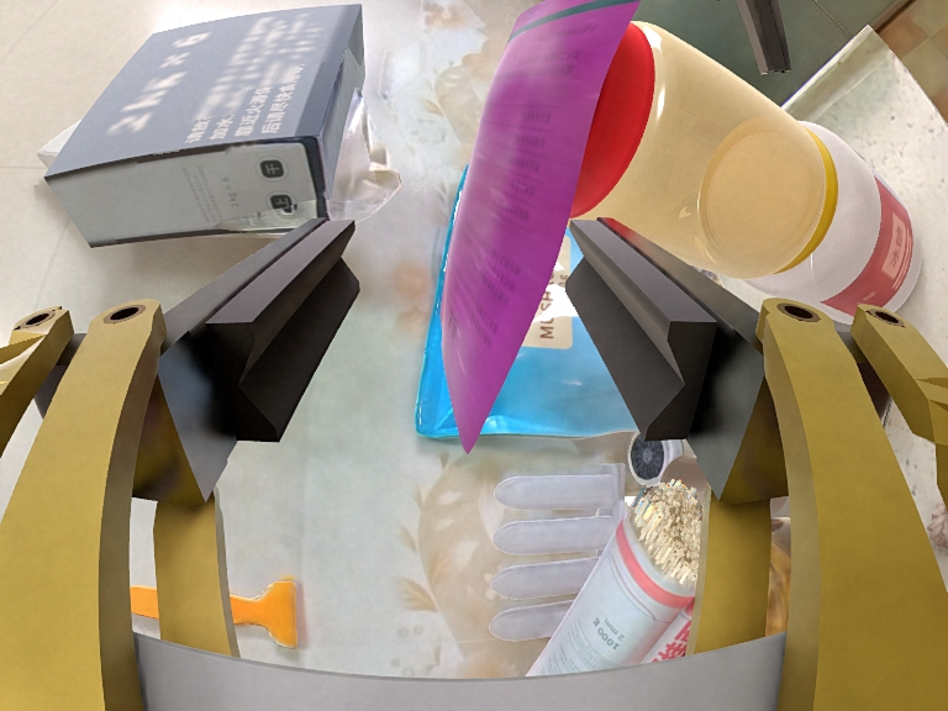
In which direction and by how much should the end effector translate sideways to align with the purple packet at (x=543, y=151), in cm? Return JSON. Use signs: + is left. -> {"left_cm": -3.2}
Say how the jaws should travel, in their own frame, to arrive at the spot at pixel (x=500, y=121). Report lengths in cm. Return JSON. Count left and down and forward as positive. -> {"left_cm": -1.9, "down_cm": -3.6, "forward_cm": 12.2}
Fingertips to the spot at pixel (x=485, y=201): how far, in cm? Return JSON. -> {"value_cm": 11.7}
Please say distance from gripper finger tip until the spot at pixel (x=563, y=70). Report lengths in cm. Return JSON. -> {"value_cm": 9.7}
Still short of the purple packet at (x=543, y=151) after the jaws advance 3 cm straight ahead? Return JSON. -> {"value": true}
